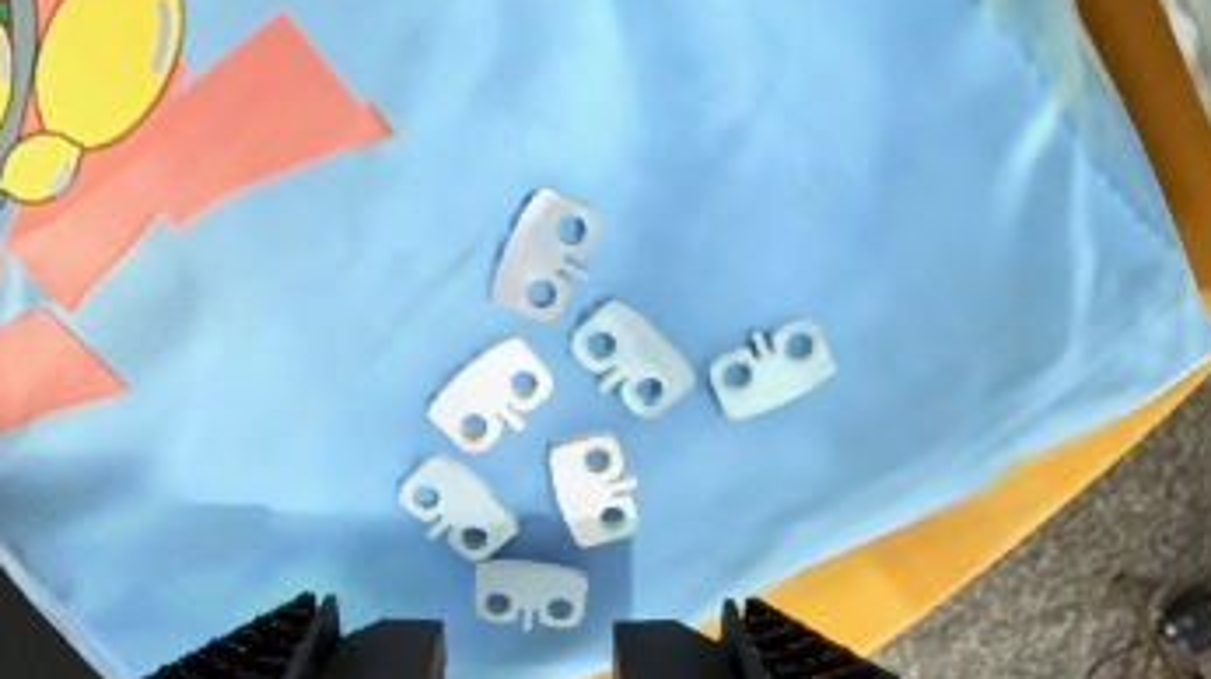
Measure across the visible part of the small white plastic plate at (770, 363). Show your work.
Physical span ≈ 1.7 cm
Opposite edges: (718, 390), (822, 338)
Span in pixels = √((822 − 718)² + (390 − 338)²) = 116 px
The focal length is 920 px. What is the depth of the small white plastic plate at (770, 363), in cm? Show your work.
Distance from the camera = focal length × physical span / span in pixels = 920 × 1.7 / 116 = 13.5 cm
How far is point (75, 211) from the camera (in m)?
0.130
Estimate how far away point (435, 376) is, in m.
0.137
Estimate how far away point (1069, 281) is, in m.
0.128
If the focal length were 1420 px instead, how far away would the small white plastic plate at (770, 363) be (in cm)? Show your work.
Distance from the camera = focal length × physical span / span in pixels = 1420 × 1.7 / 116 = 20.8 cm
